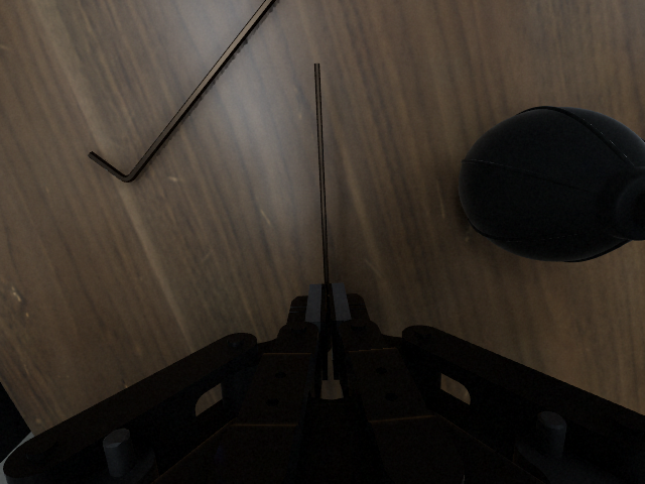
Going by the picture from the wrist, should the gripper shift up or shift down to point at the hex key near 258,13?
(A) down
(B) up
B
how far ahead of the gripper tips is the hex key near 258,13 along its axis
(A) 0.9in
(B) 2.2in
(C) 1.4in
(D) 0.5in
C
Left or right of the claw is the hex key near 258,13?
(A) left
(B) right
A
